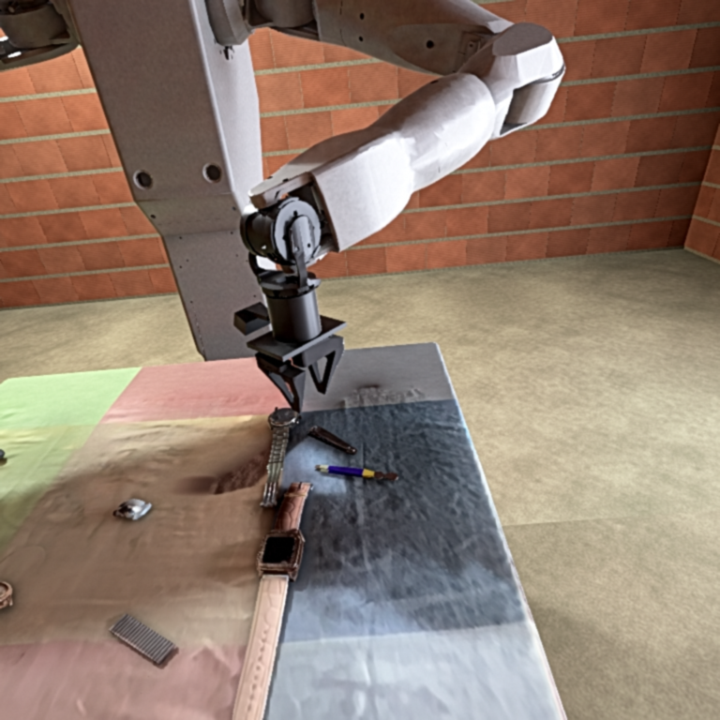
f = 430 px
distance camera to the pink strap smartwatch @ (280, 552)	424 millimeters
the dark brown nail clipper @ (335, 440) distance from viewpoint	569 millimeters
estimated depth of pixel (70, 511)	514 millimeters
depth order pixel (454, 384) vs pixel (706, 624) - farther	pixel (454, 384)
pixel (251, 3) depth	744 millimeters
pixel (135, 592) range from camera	416 millimeters
